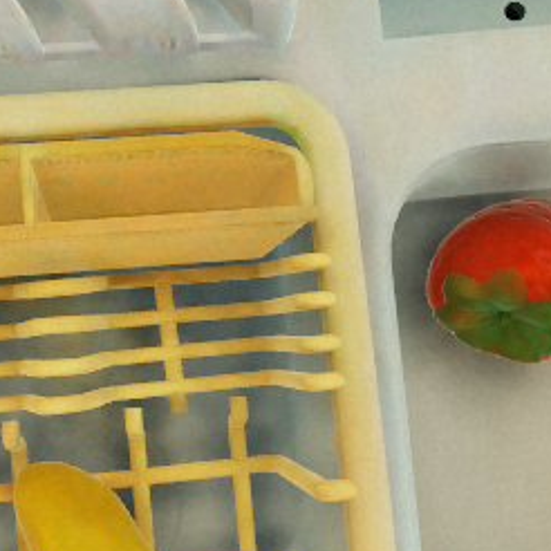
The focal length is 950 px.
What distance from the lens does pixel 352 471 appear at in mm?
188

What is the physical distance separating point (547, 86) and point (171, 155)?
8.3 centimetres

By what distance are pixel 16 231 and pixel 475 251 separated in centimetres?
10.7

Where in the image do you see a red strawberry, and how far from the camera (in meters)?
[518, 269], 0.222 meters

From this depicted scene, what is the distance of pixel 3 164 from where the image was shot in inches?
7.31

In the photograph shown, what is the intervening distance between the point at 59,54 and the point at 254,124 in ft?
0.14

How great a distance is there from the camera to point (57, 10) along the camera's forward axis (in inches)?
7.59

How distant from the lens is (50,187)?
201 mm

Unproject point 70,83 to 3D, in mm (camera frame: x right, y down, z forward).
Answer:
(-42, -39, 192)

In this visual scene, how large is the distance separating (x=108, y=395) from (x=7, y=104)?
67mm

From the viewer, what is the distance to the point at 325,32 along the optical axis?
0.658 ft

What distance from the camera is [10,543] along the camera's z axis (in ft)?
0.78

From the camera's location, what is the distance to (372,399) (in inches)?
7.45

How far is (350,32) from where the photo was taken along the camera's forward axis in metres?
0.20

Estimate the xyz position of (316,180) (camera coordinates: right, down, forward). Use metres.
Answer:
(0.008, -0.019, 0.191)
